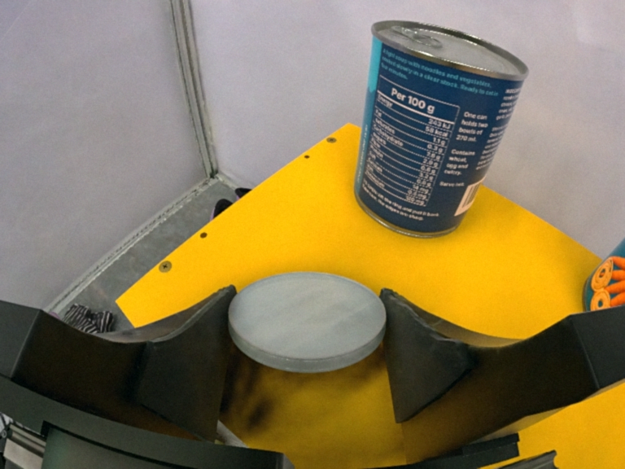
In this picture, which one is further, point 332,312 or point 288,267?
point 288,267

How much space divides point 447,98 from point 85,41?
591 millimetres

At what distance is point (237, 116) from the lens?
61.0cm

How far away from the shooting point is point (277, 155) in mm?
610

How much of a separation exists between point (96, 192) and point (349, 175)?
59.0cm

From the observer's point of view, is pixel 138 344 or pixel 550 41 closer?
pixel 138 344

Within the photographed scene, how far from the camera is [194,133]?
700 mm

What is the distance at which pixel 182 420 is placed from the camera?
0.079 meters

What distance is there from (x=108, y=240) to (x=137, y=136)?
25.7 centimetres

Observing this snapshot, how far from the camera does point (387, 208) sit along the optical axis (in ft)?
0.596

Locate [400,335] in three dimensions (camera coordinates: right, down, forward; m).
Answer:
(0.034, 0.038, 0.112)

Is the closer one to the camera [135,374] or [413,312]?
[135,374]

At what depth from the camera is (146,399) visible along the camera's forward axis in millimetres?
61

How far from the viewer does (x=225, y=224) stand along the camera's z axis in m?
0.194

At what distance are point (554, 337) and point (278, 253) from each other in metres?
0.154

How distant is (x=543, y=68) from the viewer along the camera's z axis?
0.227m

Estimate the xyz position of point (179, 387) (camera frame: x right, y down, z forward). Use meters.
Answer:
(-0.040, 0.046, 0.080)
